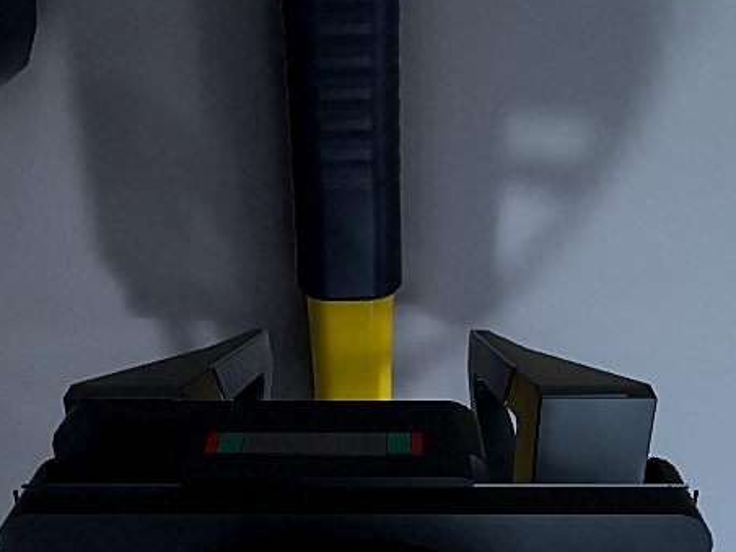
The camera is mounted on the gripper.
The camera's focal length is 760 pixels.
<question>Need depth of point (707, 111) from the camera.</question>
<answer>Around 195 millimetres.</answer>
<question>Need depth of point (507, 248) from the camera.</question>
<answer>213 millimetres or so.</answer>
<question>distance camera point (446, 214)</question>
<answer>About 209 millimetres from the camera.</answer>
<question>the camera and point (499, 62) less than 77 millimetres apart? True or false?</question>
<answer>False.</answer>
